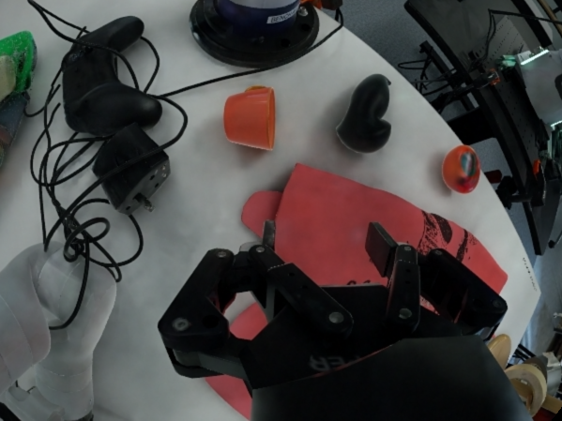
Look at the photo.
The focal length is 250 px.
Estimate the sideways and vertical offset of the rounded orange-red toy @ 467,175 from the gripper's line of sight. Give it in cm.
right 19.7 centimetres, up 2.9 centimetres

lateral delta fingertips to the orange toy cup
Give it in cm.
left 4.6 centimetres

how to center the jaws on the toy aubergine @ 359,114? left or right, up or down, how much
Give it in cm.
right 4.9 centimetres, up 8.3 centimetres

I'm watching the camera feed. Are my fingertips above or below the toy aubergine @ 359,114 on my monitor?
below

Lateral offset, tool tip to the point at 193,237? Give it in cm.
left 11.1 centimetres

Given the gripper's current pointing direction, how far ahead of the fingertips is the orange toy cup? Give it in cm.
approximately 5.0 centimetres

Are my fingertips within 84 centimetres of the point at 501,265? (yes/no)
yes

